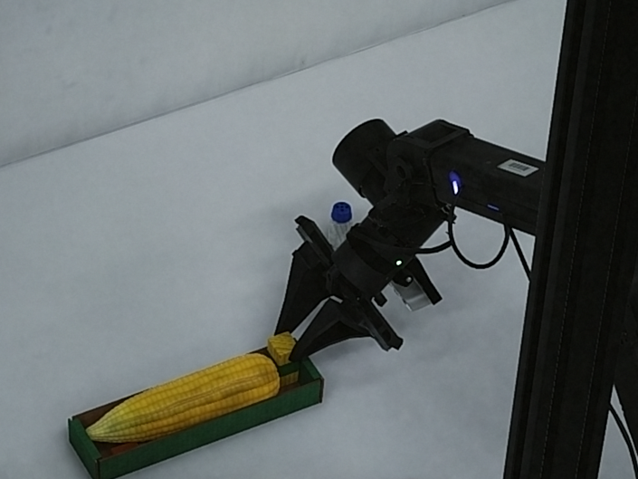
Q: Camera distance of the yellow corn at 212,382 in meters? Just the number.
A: 2.70
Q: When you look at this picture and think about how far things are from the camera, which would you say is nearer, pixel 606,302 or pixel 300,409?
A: pixel 606,302
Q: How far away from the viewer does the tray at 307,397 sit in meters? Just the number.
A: 2.74
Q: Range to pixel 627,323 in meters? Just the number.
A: 2.45
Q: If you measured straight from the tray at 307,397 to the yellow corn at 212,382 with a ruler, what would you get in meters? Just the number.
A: 0.10
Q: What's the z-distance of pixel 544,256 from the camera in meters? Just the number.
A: 1.88
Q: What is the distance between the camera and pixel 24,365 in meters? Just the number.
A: 2.78
